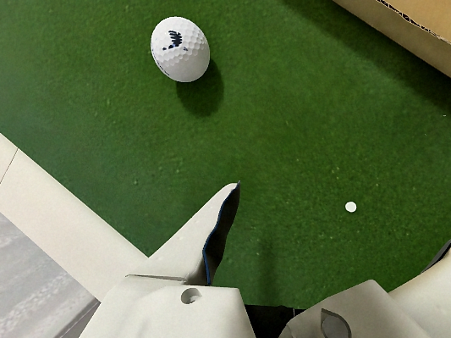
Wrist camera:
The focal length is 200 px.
Please report the distance between the fingertips and the spot at <102, 236>. -> Approx. 7.6 inches.
Looking at the gripper, is the white golf ball off to its left or its right? -> Left.
Report fingertip-to-spot at <90, 206> range. -> Approx. 7.5 inches.
How far is the spot at <58, 189> from where the fingertips are? -> Approx. 9.2 inches.
How far in front of the end effector tip, along its axis, is the white golf ball? -> Approx. 2.5 inches.
